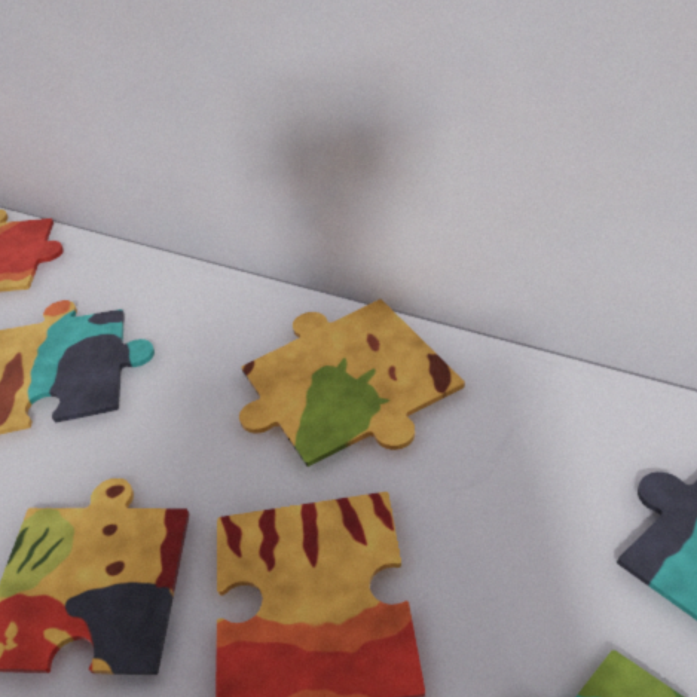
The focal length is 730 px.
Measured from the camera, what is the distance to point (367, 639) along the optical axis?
0.178 m

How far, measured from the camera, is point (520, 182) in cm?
22.0

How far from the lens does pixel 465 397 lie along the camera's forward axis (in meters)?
0.241

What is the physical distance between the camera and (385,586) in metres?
0.192

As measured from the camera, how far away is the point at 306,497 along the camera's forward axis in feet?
0.713

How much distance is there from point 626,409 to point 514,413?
0.034 meters

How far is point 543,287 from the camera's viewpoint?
0.785ft

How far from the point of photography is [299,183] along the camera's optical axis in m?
0.263

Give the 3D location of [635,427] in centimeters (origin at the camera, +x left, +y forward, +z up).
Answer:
(-8.8, 22.4, -2.6)

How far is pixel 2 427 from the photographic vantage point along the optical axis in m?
0.250

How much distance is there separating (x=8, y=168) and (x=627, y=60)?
0.275 metres

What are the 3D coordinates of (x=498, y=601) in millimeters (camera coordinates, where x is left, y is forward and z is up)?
(-40, 186, -68)

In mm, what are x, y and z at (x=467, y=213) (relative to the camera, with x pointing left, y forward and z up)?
(-37, 236, 40)

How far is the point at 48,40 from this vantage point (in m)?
0.280
